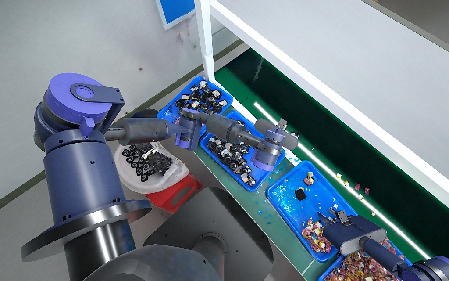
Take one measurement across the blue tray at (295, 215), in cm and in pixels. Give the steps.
Actual size ≈ 25.4 cm
Edge pixels: (292, 229), (338, 192)
Size in the image = √((338 - 292)² + (229 - 192)²) = 59 px
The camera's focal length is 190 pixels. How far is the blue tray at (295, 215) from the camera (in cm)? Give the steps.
Depth = focal length · actual size / size in the image = 190 · 25.4 / 59 = 81.8 cm
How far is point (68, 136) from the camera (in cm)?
32.3
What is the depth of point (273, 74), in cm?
104.3
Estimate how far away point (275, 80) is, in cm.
102.8
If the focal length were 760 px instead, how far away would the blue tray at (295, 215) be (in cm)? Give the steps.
Depth = focal length · actual size / size in the image = 760 · 25.4 / 59 = 327.2 cm
